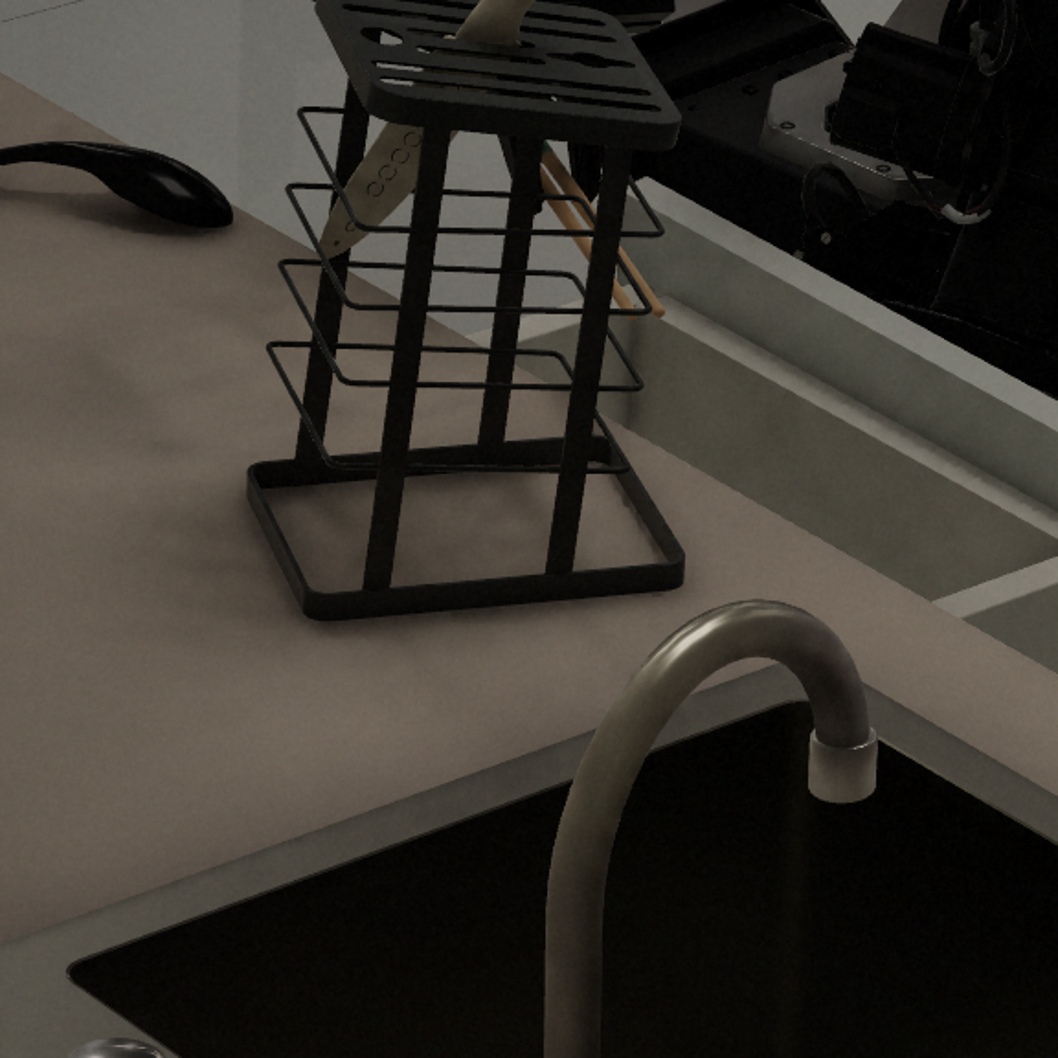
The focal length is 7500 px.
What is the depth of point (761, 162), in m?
3.46
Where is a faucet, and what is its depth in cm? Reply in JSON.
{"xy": [575, 1031], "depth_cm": 233.3}
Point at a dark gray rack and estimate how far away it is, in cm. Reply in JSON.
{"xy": [379, 601], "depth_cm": 289.3}
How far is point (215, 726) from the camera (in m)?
2.81
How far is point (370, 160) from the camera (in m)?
2.89
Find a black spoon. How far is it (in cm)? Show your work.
Location: (169, 195)
Edge pixels: (32, 143), (233, 209)
Size in pixels = sqrt((233 - 32)**2 + (209 - 143)**2) = 212 px
True size ~ 9.1 cm
Depth = focal length * true size / size in pixels = 7500 * 9.1 / 212 = 321.9 cm
